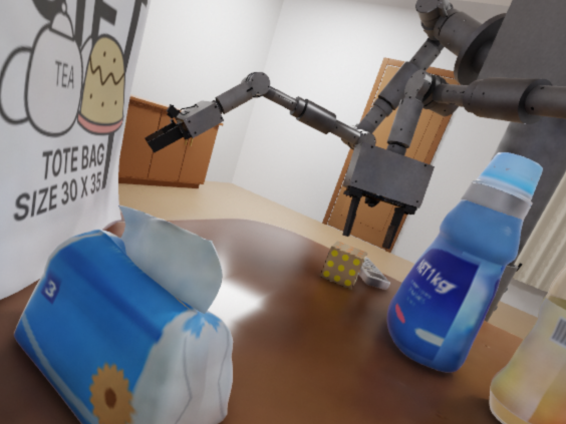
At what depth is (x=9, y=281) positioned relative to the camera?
30.4cm

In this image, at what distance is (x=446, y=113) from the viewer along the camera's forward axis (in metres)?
0.80

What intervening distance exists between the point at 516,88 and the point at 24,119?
60.3cm

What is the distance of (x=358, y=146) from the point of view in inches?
30.00

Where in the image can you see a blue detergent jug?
(434, 317)

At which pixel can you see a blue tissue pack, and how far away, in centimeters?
[105, 359], 20.8 centimeters

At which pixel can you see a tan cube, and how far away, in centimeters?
(345, 269), 60.4 centimeters

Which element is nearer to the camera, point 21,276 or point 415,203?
point 21,276

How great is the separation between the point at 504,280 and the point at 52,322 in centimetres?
86.5

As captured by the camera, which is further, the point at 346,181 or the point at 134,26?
the point at 346,181

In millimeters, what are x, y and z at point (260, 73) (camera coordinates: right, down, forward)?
(-58, -320, 993)

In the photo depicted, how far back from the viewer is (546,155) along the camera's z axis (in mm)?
794

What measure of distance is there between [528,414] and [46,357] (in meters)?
0.40

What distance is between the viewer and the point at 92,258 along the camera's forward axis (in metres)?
0.24

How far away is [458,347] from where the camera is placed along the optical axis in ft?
1.36

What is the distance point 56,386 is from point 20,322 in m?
0.06

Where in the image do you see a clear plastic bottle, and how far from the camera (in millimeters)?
(565, 367), 335 millimeters

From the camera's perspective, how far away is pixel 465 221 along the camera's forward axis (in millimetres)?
428

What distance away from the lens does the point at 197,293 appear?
21.9cm

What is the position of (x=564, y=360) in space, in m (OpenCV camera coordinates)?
(0.246, 0.134, 0.335)

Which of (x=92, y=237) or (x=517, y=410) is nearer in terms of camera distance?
(x=92, y=237)
